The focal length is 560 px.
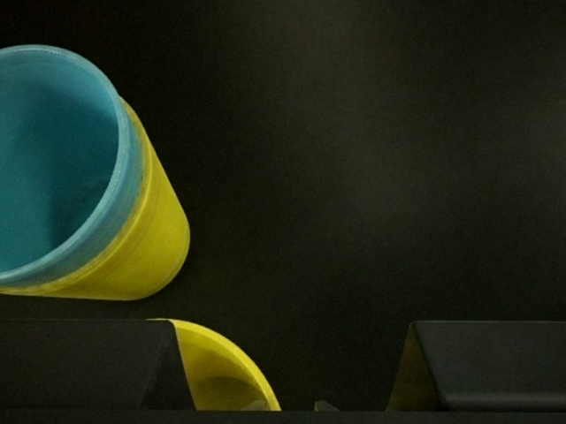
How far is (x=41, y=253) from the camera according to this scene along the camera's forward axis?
9.09 inches

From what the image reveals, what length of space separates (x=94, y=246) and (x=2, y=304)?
0.420 ft

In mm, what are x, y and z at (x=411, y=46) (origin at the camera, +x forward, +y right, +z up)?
(278, 63, 82)

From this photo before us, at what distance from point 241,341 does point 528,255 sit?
0.13 metres

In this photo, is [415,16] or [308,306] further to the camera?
[415,16]

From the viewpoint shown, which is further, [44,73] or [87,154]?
[87,154]

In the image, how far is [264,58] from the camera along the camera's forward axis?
0.946ft

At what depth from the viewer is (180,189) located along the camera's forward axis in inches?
10.71

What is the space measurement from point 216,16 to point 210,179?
9.4 centimetres

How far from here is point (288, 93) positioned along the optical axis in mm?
280

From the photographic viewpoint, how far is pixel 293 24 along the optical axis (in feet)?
0.96

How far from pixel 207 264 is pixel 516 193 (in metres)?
0.14

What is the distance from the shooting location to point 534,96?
0.26m

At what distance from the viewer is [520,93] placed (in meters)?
0.26

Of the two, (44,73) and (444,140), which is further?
(444,140)

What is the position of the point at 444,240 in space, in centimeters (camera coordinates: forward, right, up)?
(24.6, 7.0, -1.3)

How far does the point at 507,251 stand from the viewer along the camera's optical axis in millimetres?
241
